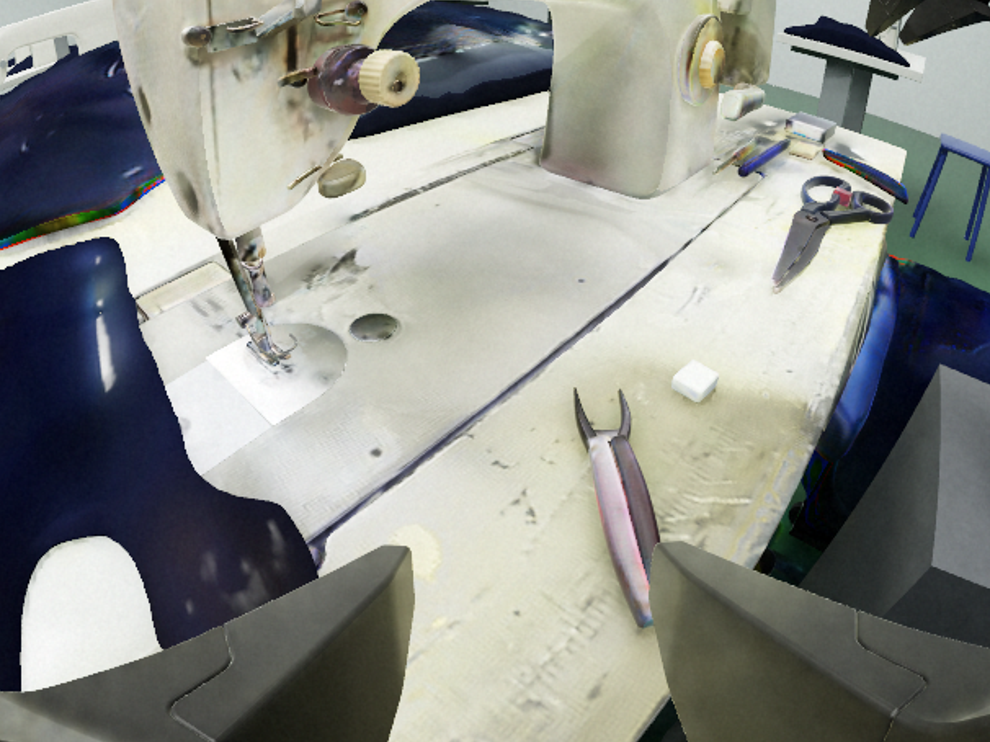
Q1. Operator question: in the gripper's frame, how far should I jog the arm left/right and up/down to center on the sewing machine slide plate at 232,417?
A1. 11.7cm left, 1.5cm down

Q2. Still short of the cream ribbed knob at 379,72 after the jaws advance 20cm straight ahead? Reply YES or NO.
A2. NO

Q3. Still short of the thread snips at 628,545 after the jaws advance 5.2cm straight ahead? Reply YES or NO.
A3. YES

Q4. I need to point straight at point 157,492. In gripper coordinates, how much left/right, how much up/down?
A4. 12.9cm left, 3.2cm down

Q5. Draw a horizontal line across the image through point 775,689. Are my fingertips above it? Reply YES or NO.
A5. YES

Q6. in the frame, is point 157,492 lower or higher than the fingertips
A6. higher

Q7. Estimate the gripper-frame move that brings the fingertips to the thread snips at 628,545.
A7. 3.3cm right, 3.8cm down, 8.3cm forward

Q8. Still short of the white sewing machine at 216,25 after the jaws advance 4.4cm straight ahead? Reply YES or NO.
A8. YES

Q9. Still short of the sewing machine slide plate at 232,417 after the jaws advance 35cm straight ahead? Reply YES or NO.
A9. NO

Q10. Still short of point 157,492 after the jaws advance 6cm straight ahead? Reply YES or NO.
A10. YES

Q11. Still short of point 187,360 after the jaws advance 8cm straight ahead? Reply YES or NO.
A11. YES

